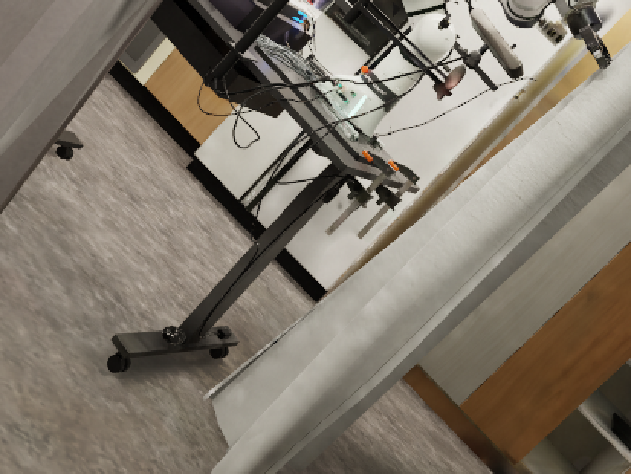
Input: Depth-wise, the surface at (442, 288) or the surface at (130, 271): which comes first?
Output: The surface at (442, 288).
Input: What is the distance between the camera and the surface at (347, 60)?
Output: Around 3.89 m.
Input: The surface at (588, 113) and the surface at (167, 248): which is further from the camera?
Output: The surface at (167, 248).
